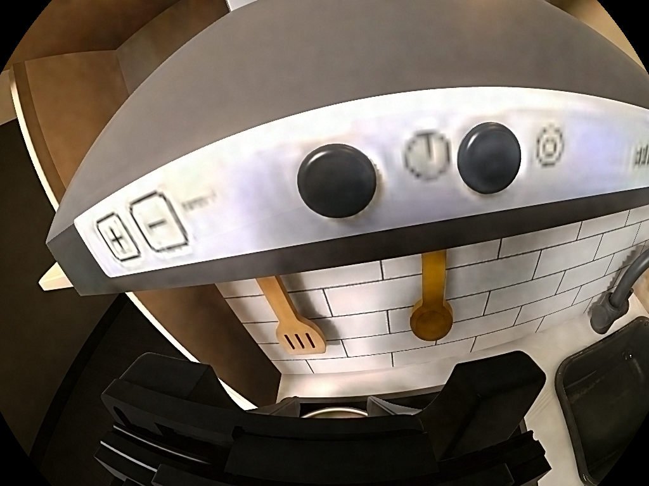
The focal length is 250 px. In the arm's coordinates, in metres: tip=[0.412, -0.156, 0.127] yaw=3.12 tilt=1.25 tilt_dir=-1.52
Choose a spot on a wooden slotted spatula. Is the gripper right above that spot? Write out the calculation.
Wooden slotted spatula: at (312, 342)
Spot straight below the gripper: (361, 439)
Error right in the image ≈ -0.028 m
Error up in the image ≈ 0.074 m
Image right, in the arm's axes = (cos(yaw), sin(yaw)) = (cos(3.12), sin(3.12)) = (-1.000, 0.022)
Image up, in the arm's axes = (-sin(yaw), cos(yaw)) = (-0.022, -1.000)
Move = error right · image right + error up · image up = -0.028 · (-1.000, 0.022) + 0.074 · (-0.022, -1.000) = (0.026, -0.075) m
New position = tip + move = (0.412, -0.156) + (0.026, -0.075) = (0.438, -0.231) m
Distance to move = √(0.026² + (-0.075)²) = 0.079 m
Lined up (within 0.02 m)? 0.079 ≥ 0.02, so no
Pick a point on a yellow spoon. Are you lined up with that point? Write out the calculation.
Yellow spoon: at (425, 322)
Spot straight below the gripper: (361, 439)
Error right in the image ≈ 0.073 m
Error up in the image ≈ 0.066 m
Image right, in the arm's axes = (cos(yaw), sin(yaw)) = (cos(3.12), sin(3.12)) = (-1.000, 0.022)
Image up, in the arm's axes = (-sin(yaw), cos(yaw)) = (-0.022, -1.000)
Move = error right · image right + error up · image up = 0.073 · (-1.000, 0.022) + 0.066 · (-0.022, -1.000) = (-0.074, -0.064) m
New position = tip + move = (0.412, -0.156) + (-0.074, -0.064) = (0.338, -0.220) m
Distance to move = √((-0.074)² + (-0.064)²) = 0.098 m
Lined up (within 0.02 m)? 0.098 ≥ 0.02, so no
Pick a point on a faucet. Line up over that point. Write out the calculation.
Faucet: at (596, 320)
Spot straight below the gripper: (361, 439)
Error right in the image ≈ 0.333 m
Error up in the image ≈ 0.043 m
Image right, in the arm's axes = (cos(yaw), sin(yaw)) = (cos(3.12), sin(3.12)) = (-1.000, 0.022)
Image up, in the arm's axes = (-sin(yaw), cos(yaw)) = (-0.022, -1.000)
Move = error right · image right + error up · image up = 0.333 · (-1.000, 0.022) + 0.043 · (-0.022, -1.000) = (-0.334, -0.036) m
New position = tip + move = (0.412, -0.156) + (-0.334, -0.036) = (0.078, -0.192) m
Distance to move = √((-0.334)² + (-0.036)²) = 0.336 m
Already lined up (within 0.02 m)? 0.336 ≥ 0.02, so no
